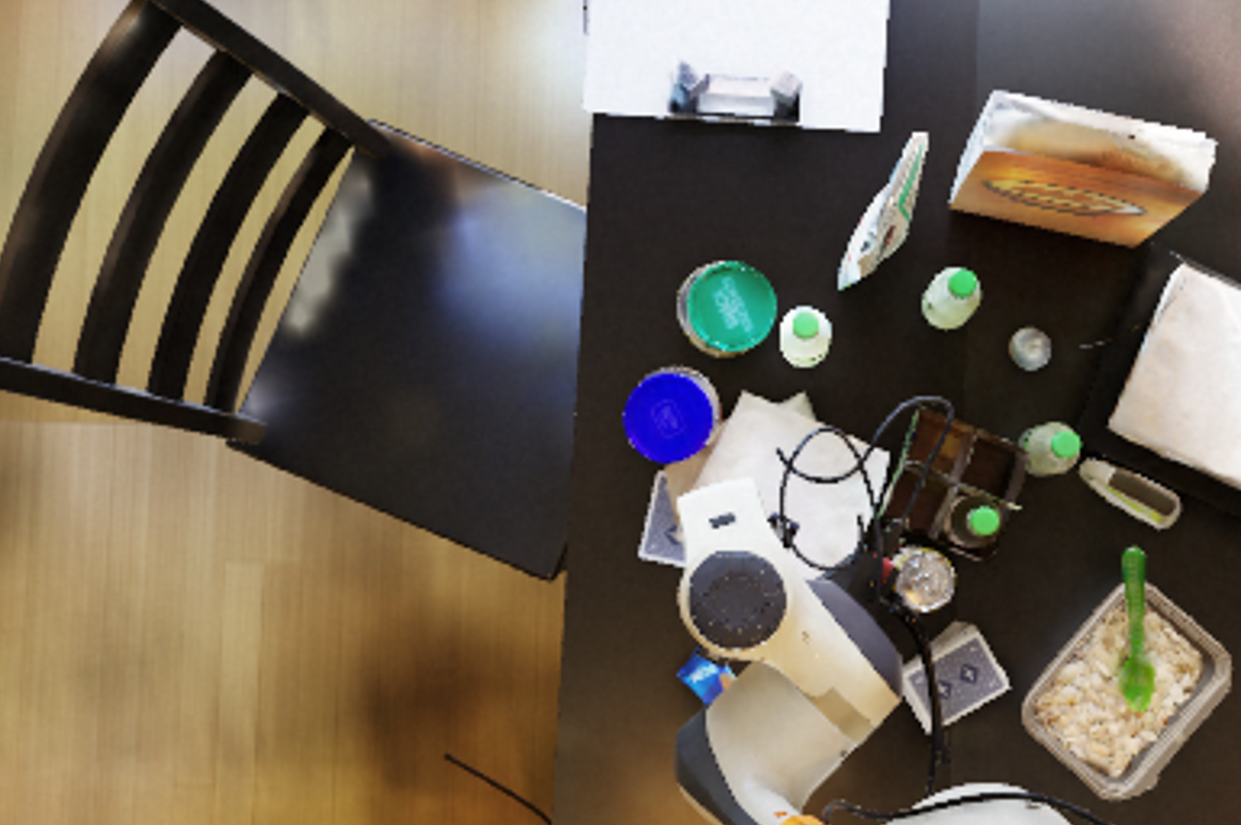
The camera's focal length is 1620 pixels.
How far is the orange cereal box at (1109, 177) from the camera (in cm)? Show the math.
Physical size ≈ 20.4 cm
Endpoints: (967, 147), (1198, 197)
Size in the image = sqrt((1198 - 967)^2 + (197 - 147)^2) = 236 px
Distance from the camera = focal length * physical size / size in the image = 1620 * 20.4 / 236 = 140.0 cm
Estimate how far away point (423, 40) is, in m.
2.410
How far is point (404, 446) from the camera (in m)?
1.891
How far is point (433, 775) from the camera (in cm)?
232.0
